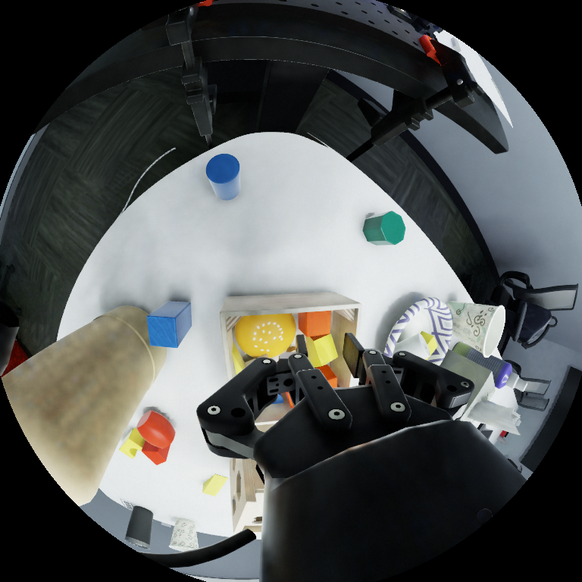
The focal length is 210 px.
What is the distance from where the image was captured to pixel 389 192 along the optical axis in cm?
104.3

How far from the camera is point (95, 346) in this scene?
4.06 inches

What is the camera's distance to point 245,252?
22.0cm

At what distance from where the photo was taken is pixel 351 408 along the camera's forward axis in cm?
7.7

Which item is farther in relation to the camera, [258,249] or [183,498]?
[183,498]

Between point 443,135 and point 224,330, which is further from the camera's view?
point 443,135

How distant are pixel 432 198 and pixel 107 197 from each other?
6.538 ft

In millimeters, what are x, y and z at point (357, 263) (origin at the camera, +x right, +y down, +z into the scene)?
(83, -35, 252)

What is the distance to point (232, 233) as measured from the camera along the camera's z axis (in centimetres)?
21.3

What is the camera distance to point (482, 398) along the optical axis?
0.21m

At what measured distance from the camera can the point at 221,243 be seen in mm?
213

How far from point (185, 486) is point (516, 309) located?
171.8cm

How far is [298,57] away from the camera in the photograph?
83mm

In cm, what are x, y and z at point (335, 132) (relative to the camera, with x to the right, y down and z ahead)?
(24.7, -88.0, 91.3)

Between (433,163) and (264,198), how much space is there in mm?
1500

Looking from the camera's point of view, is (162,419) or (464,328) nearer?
(162,419)

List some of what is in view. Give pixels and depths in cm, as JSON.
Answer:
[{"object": "paper cup", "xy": [471, 328], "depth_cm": 23.5}, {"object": "blue cylinder block", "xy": [218, 170], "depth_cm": 14.6}, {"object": "red rounded block", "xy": [156, 424], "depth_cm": 19.7}]

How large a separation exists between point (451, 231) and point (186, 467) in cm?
187.1
